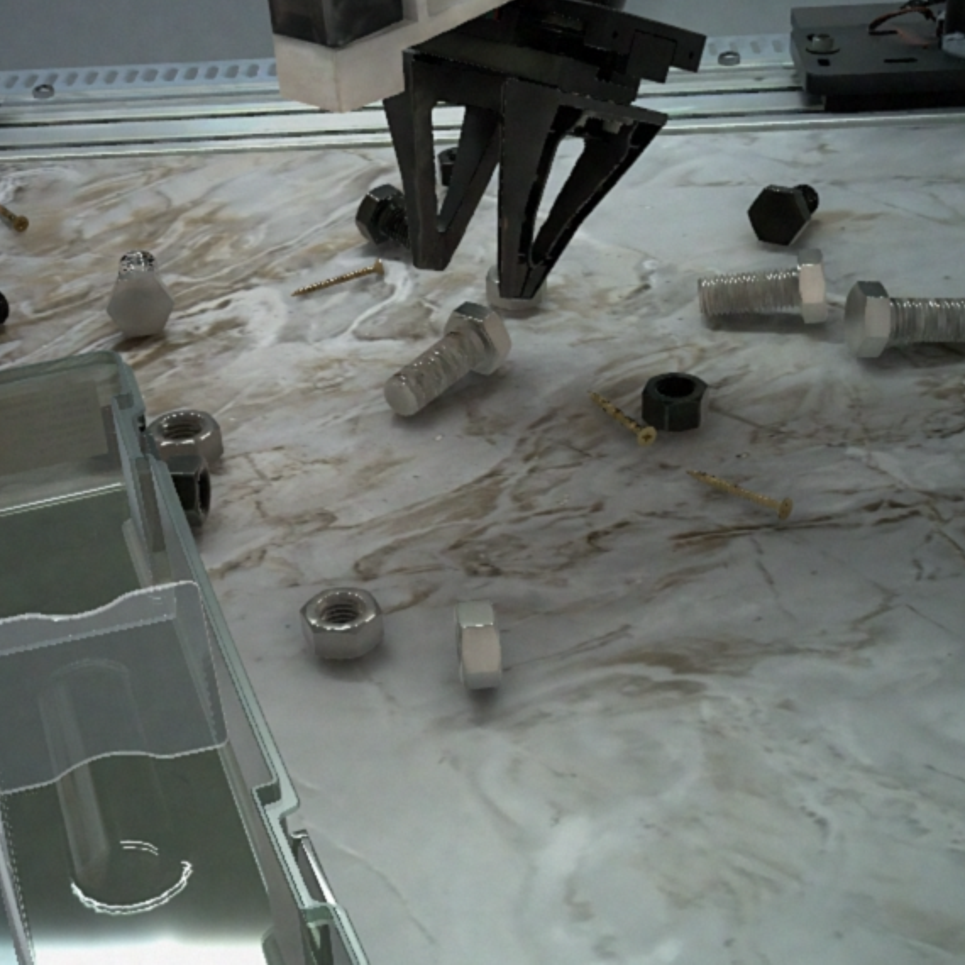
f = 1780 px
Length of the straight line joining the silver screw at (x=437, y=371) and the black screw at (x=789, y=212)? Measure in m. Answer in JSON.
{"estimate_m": 0.180}
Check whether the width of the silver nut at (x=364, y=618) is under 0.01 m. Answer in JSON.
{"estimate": false}
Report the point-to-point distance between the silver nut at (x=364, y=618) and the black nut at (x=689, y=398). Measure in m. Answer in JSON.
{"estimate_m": 0.155}
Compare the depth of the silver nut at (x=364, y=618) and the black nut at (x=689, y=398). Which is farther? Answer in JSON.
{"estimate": "black nut"}
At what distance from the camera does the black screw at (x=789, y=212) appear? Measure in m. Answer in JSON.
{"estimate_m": 0.711}
